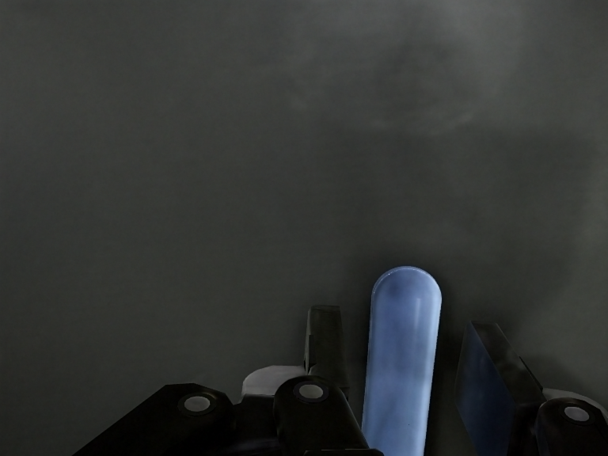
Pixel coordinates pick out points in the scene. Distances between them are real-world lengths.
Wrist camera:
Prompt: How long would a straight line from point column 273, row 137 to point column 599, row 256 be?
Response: about 8.3 cm

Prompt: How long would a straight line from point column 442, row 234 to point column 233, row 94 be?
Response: about 5.9 cm

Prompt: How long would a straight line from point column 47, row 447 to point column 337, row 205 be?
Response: about 9.8 cm

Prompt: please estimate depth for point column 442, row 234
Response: about 17.1 cm

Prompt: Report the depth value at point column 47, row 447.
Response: about 18.6 cm

